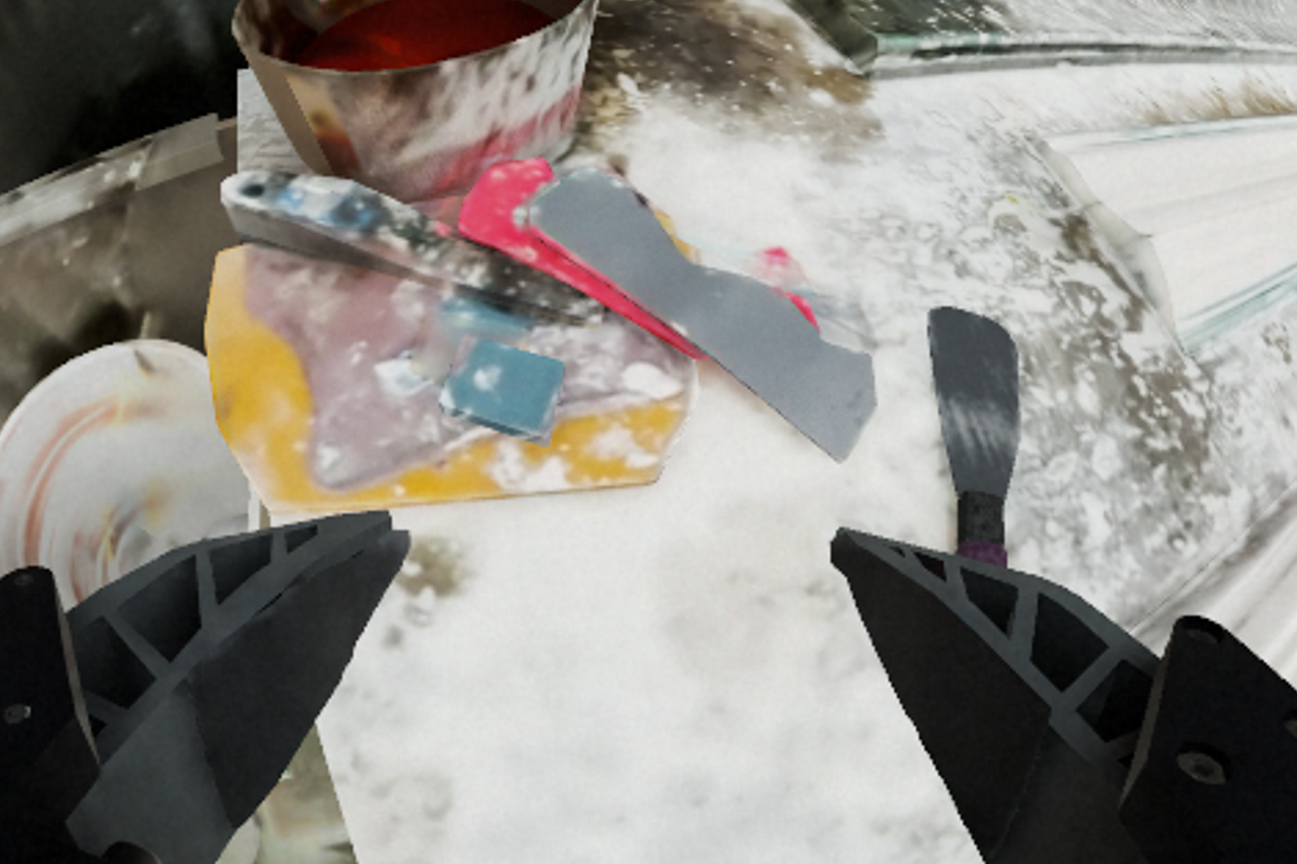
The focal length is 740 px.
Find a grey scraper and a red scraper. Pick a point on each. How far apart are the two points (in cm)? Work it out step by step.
Grey scraper: pixel (718, 313), depth ≈ 27.8 cm
Red scraper: pixel (492, 208), depth ≈ 28.5 cm
Difference across the image ≈ 9.8 cm
Depth difference = 28.5 − 27.8 = 0.7 cm
Distance = √(difference across the image² + depth difference²) = √(9.8² + 0.7²) = 9.8 cm
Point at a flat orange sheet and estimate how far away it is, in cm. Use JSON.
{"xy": [340, 351], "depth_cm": 26.2}
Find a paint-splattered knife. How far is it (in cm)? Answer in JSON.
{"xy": [285, 219], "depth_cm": 26.9}
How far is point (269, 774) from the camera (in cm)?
7.2
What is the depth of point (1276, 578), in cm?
23.5
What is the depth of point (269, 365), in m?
0.256
